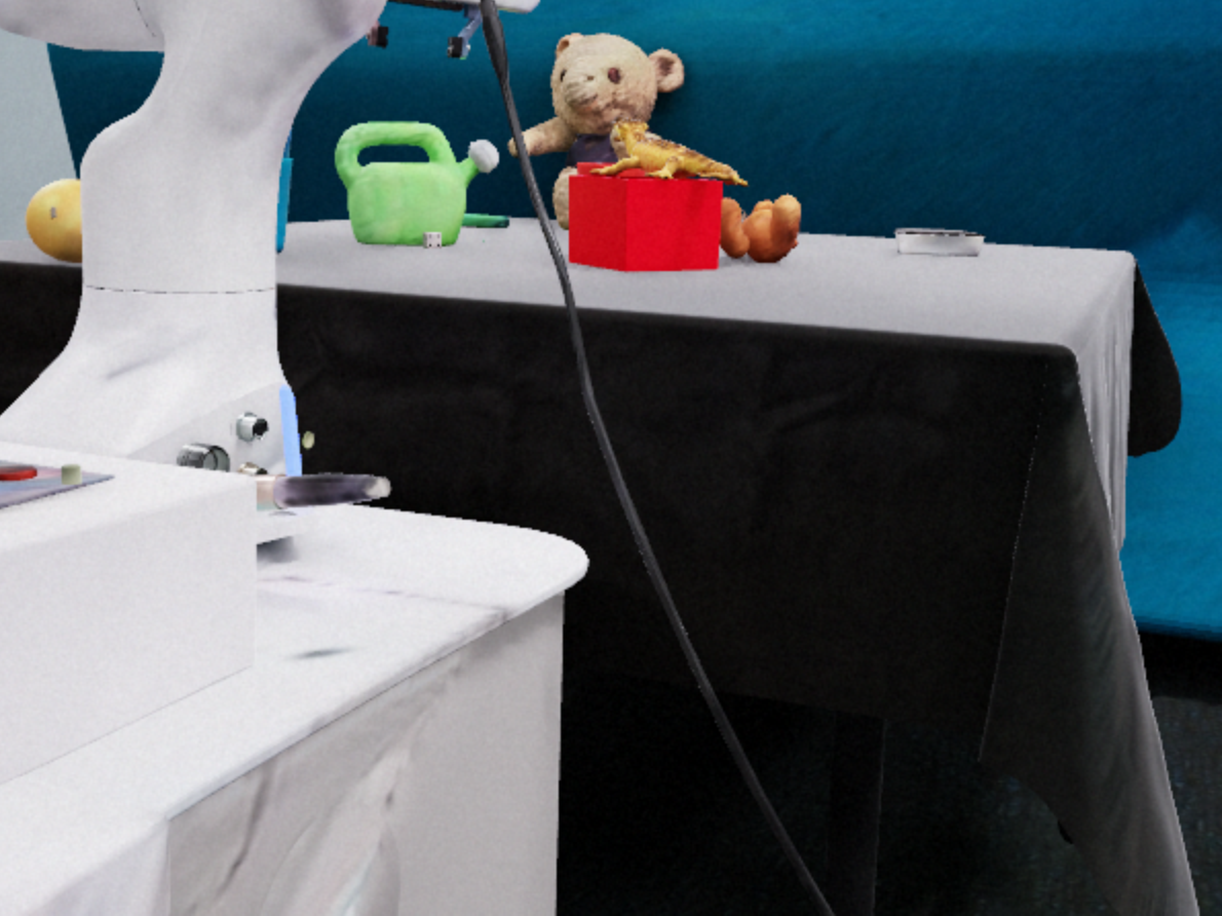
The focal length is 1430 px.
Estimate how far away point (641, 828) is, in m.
1.428
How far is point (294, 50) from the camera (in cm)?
80.6
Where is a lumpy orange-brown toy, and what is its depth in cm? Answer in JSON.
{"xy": [765, 231], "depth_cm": 137.6}
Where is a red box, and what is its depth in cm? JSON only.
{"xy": [664, 237], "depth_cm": 125.3}
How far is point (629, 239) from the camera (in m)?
1.233
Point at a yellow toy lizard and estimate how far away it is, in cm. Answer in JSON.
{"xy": [662, 153], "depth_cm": 128.4}
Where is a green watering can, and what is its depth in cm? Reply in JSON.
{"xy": [417, 204], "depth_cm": 143.7}
